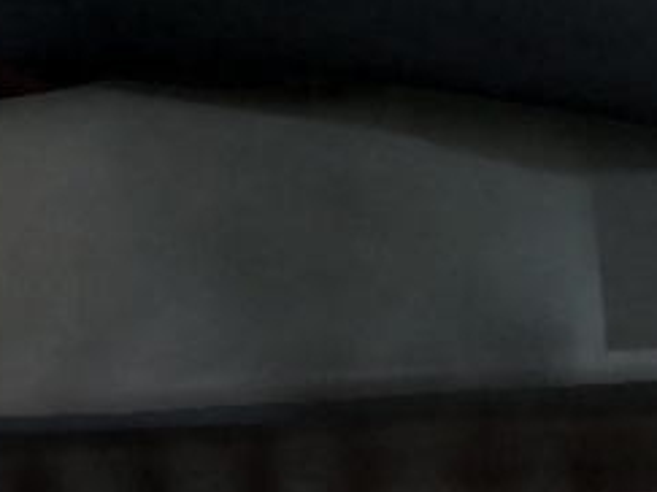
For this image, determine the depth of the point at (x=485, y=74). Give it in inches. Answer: Roughly 16.8 inches from the viewpoint.
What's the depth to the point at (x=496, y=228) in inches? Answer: Depth: 16.8 inches.
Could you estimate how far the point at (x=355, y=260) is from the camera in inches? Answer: Somewhere near 16.7 inches.
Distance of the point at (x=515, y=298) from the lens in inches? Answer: Around 16.7 inches.
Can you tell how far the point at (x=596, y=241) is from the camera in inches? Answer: The depth is 16.8 inches.
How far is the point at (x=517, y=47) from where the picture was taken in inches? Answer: Somewhere near 16.6 inches.
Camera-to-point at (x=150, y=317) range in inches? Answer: Close to 16.6 inches.
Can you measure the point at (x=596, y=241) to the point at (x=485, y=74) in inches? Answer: roughly 0.7 inches
